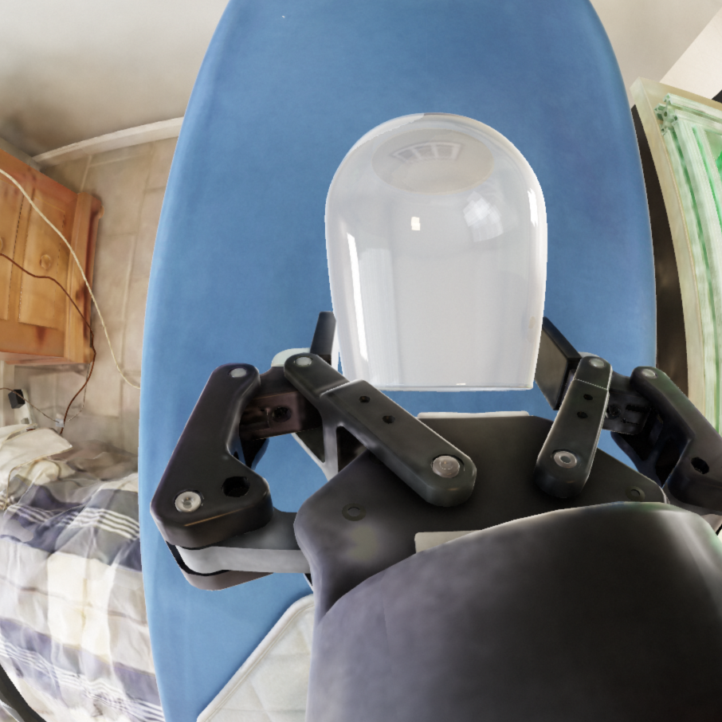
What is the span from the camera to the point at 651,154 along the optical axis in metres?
0.357

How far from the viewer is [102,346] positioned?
119.0 cm

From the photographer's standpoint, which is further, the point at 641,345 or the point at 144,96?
the point at 144,96

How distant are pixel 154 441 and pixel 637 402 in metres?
0.253

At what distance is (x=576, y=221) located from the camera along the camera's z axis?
233mm

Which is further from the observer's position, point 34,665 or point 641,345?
point 34,665

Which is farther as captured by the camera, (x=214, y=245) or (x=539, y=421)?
(x=214, y=245)

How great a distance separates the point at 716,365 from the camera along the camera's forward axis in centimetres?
29.9

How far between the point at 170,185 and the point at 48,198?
1.124 m

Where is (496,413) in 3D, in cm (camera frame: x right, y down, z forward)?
(3.5, 1.3, 10.2)

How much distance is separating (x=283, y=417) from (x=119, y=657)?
601 millimetres

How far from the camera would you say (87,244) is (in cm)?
112.4

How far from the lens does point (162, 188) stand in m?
1.201

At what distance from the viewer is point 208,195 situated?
0.238 meters

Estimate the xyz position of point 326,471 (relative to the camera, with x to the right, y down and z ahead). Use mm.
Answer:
(-10, 31, 113)

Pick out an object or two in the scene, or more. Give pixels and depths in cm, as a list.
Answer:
- clear cup (432, 221): 11.7 cm

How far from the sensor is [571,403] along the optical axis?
93 mm

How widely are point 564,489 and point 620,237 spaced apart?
9.30 inches
